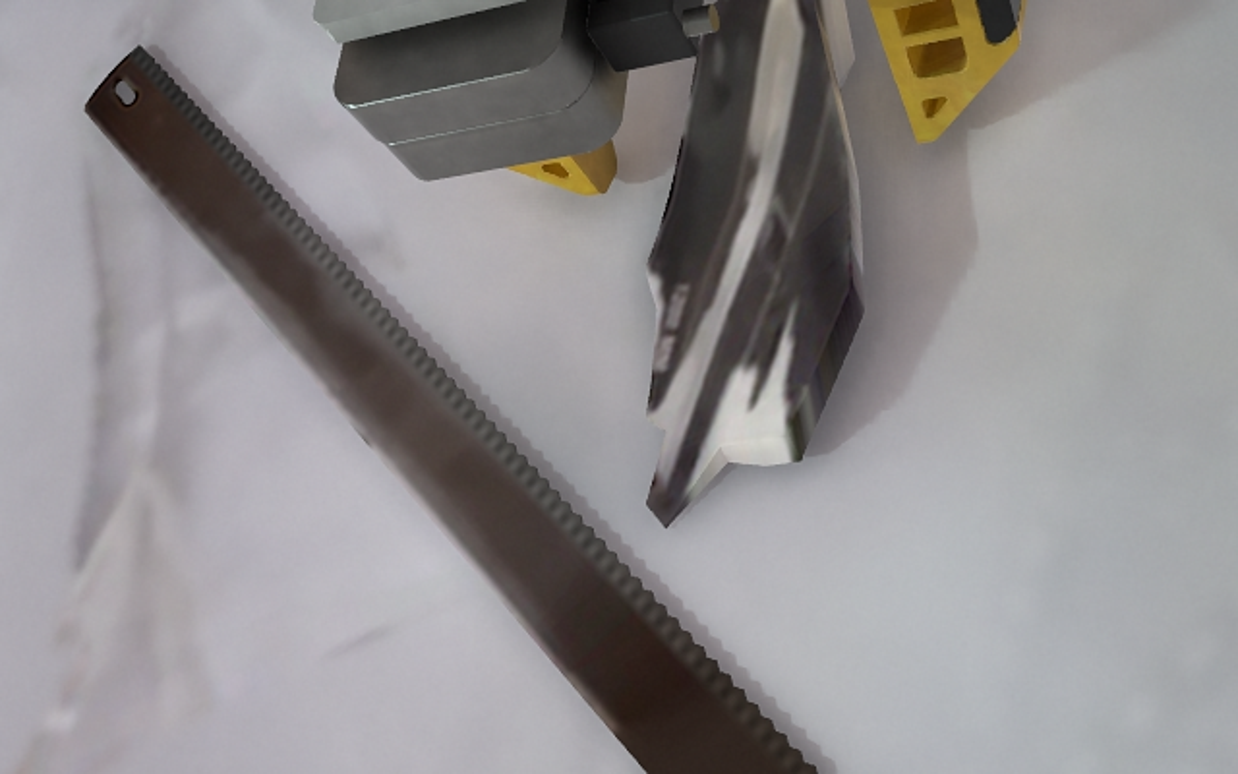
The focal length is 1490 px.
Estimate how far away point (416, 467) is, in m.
0.349
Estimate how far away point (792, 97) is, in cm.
32.4
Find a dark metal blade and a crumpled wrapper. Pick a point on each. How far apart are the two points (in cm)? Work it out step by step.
Dark metal blade: pixel (449, 434), depth: about 34.8 cm
Crumpled wrapper: pixel (720, 275), depth: about 32.6 cm
Difference across the image: about 7.1 cm
Depth difference = 34.8 - 32.6 = 2.2 cm
Total distance = sqrt(difference across the image^2 + depth difference^2) = sqrt(7.1^2 + 2.2^2) = 7.4 cm
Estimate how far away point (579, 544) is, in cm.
32.4
